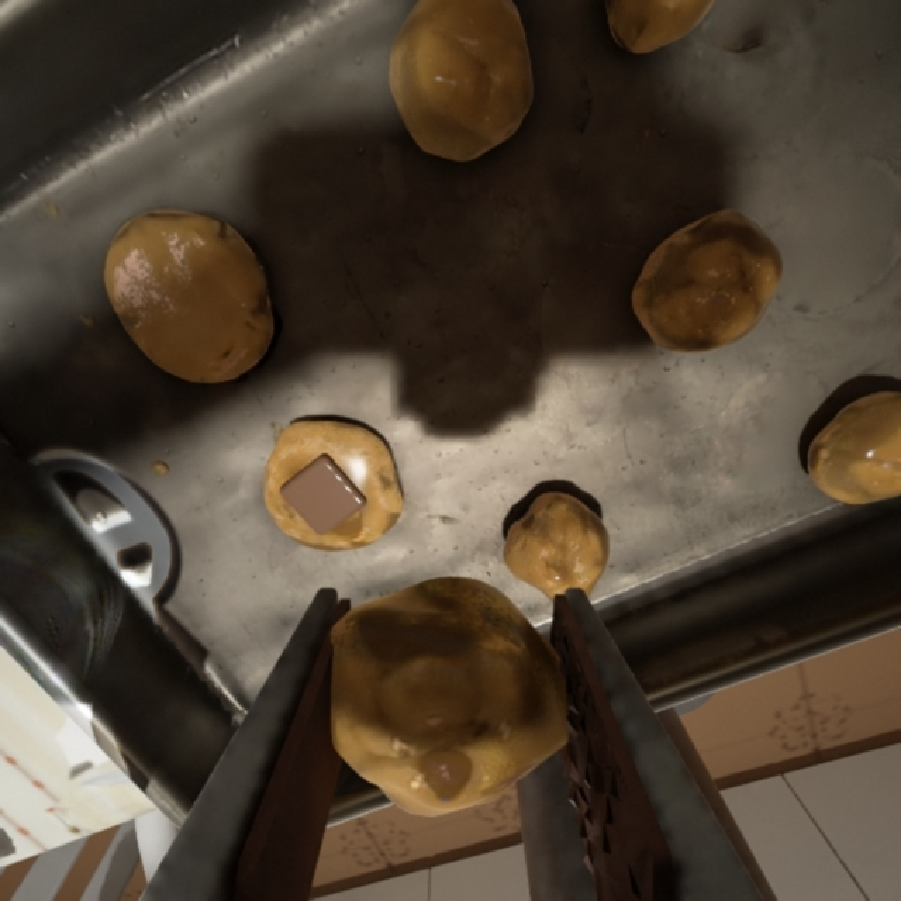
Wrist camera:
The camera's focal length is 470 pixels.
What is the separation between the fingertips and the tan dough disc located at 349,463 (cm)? 11.3
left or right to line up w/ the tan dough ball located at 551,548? right
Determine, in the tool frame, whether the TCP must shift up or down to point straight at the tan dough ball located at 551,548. down
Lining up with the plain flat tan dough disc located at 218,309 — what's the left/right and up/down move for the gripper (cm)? 8.8 left, then 6.7 up
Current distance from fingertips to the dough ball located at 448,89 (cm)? 15.2
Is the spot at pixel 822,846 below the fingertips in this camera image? yes
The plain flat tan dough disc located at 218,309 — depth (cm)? 17.8
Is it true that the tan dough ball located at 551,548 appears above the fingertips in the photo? yes
